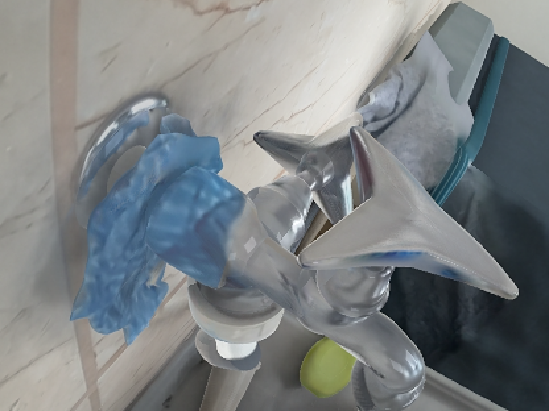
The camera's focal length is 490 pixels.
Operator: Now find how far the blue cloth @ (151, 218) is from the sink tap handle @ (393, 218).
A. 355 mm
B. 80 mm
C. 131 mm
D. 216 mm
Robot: B
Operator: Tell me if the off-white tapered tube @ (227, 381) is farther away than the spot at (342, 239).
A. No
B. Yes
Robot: B
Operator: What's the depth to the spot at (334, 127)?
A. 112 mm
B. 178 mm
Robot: B
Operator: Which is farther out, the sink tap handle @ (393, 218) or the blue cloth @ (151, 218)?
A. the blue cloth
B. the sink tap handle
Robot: A
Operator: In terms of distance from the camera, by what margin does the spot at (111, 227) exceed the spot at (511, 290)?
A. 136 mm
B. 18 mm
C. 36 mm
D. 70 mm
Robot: C
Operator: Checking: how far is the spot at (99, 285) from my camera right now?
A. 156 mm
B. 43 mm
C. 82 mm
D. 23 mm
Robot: A
